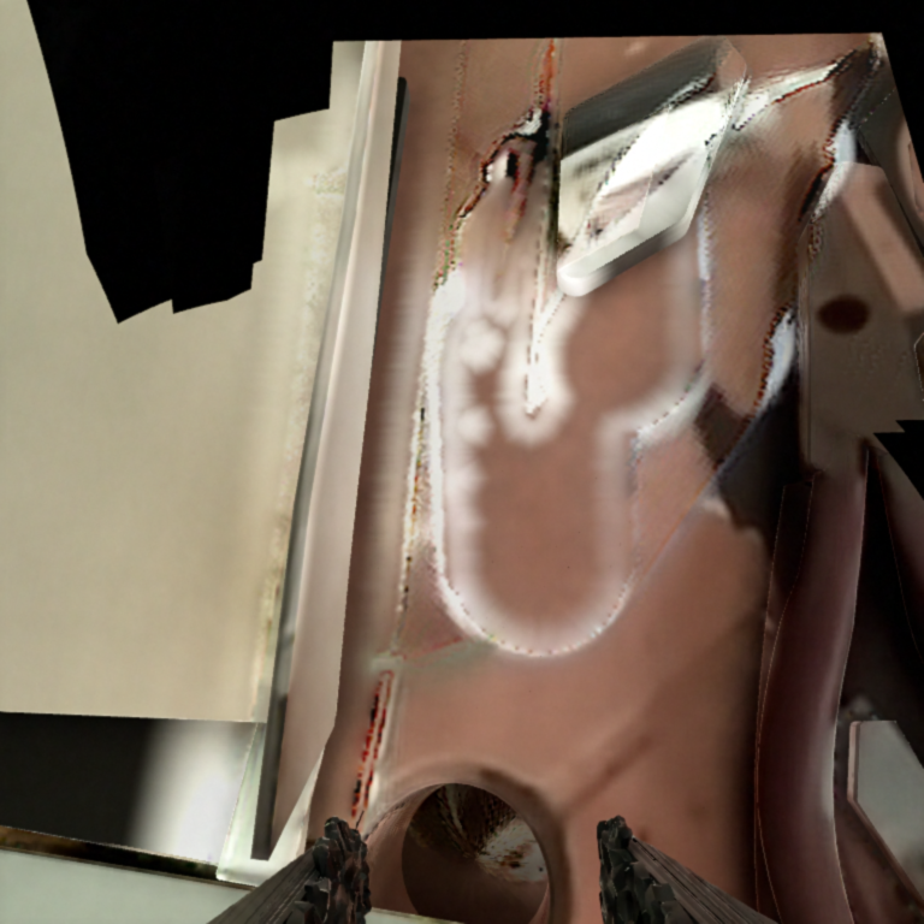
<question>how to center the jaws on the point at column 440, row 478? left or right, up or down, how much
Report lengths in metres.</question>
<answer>Left: 0.007 meters / up: 0.043 meters</answer>
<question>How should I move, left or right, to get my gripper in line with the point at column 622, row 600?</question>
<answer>Right</answer>
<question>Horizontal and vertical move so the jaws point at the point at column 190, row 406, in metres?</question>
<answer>Left: 0.061 meters / up: 0.060 meters</answer>
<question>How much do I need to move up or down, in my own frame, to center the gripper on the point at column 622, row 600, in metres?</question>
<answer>Up: 0.019 meters</answer>
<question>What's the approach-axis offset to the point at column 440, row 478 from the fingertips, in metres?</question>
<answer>Approx. 0.077 meters</answer>
